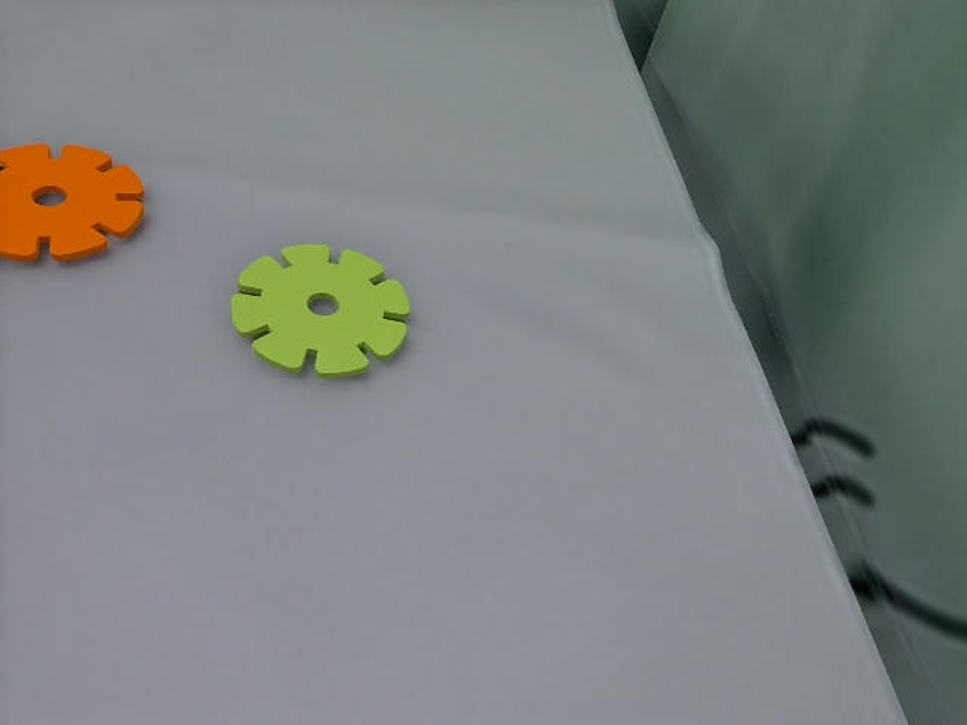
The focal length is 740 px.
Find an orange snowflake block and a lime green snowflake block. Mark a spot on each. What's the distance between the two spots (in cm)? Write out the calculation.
Orange snowflake block: pixel (79, 233), depth ~ 13.4 cm
Lime green snowflake block: pixel (334, 361), depth ~ 12.9 cm
Offset in the image plane ~ 5.3 cm
Depth offset = 13.4 - 12.9 = 0.5 cm
Distance = sqrt(offset in the image plane**2 + depth offset**2) = sqrt(5.3**2 + 0.5**2) = 5.3 cm
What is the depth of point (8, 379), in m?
0.115
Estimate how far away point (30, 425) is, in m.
0.112
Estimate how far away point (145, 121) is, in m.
0.163
